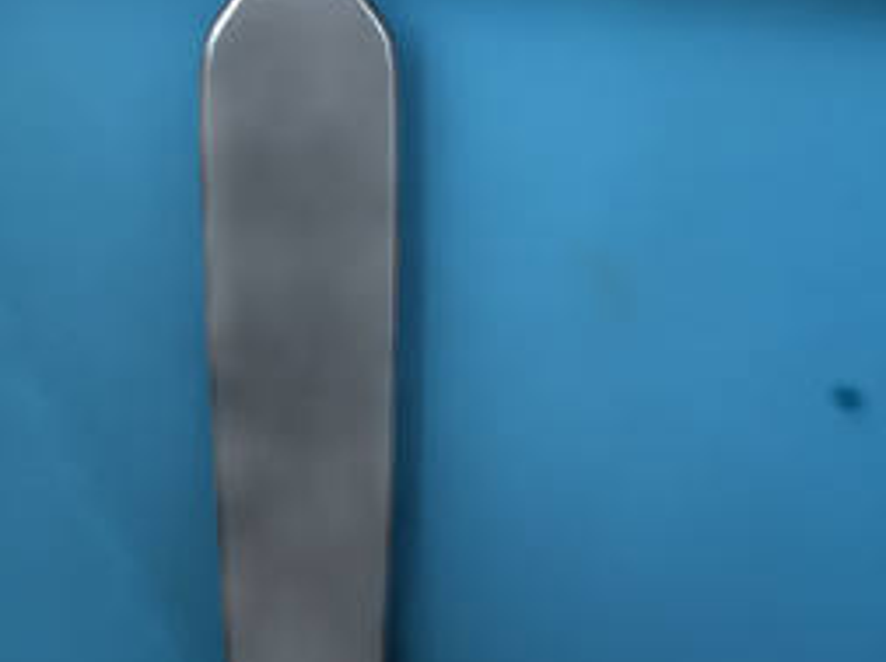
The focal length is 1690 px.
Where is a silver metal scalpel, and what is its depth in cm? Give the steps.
Pixel: (327, 544)
Edges: (214, 465), (395, 465)
Apparent size = 395 - 214 = 181 px
Real size ≈ 1.1 cm
Distance = focal length · real size / apparent size = 1690 · 1.1 / 181 = 10.3 cm
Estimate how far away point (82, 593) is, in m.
0.104
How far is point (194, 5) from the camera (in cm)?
9.1
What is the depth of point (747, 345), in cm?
9.9
